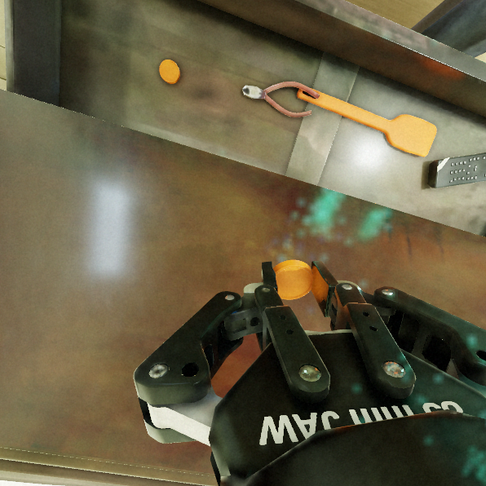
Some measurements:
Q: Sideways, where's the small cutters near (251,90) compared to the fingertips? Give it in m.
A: 0.017 metres left.
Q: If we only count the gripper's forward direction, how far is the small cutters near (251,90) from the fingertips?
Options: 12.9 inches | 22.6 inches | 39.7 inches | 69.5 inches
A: 12.9 inches
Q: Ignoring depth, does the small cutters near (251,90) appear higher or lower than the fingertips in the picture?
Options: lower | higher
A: higher
